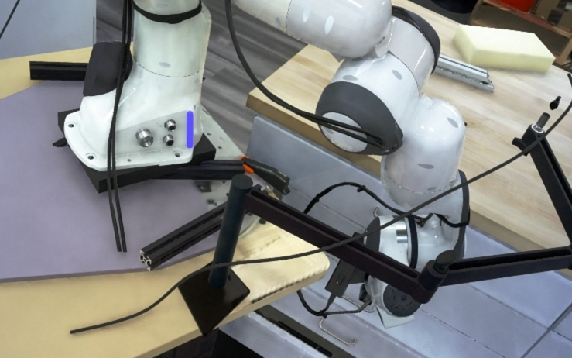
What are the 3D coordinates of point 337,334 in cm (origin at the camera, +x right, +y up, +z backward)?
(13.7, -41.5, -157.6)

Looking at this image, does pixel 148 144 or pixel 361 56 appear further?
pixel 148 144

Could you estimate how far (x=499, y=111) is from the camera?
1477 mm

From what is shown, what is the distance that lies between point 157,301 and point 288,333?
0.913 meters

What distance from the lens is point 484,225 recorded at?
3.877 ft

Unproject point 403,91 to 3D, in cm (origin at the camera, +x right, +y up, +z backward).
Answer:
(14.6, 10.9, -73.2)

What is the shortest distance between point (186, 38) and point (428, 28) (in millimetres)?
332

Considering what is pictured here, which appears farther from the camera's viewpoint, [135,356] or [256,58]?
[256,58]

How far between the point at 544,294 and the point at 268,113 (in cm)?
68.9

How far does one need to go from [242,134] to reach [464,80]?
123.0 centimetres

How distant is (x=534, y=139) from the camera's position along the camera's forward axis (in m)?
0.885

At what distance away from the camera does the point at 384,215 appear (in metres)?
1.295

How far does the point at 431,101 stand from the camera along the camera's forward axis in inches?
30.82

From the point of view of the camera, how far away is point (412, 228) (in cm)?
104.1

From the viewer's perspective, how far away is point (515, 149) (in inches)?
53.87

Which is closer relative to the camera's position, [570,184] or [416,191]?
[416,191]

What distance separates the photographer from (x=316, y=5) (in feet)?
2.246

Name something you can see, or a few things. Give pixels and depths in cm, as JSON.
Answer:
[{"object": "silver aluminium profile", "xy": [463, 70], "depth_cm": 152.1}, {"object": "yellow foam block", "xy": [522, 44], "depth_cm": 167.4}]
